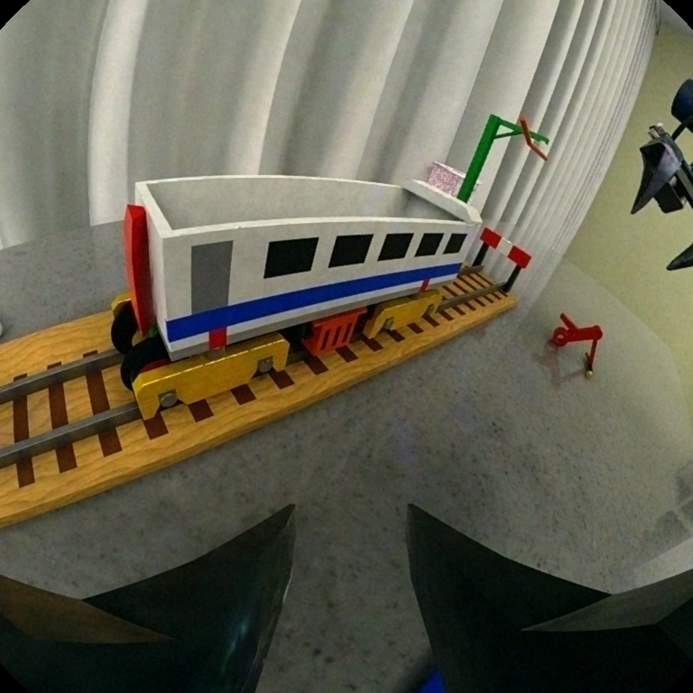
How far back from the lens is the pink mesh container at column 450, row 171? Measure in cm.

44

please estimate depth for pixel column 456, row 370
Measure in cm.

22

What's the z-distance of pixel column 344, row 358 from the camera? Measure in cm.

18

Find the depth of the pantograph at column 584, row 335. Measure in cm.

28

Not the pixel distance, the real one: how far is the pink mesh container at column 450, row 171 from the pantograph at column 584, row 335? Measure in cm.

32

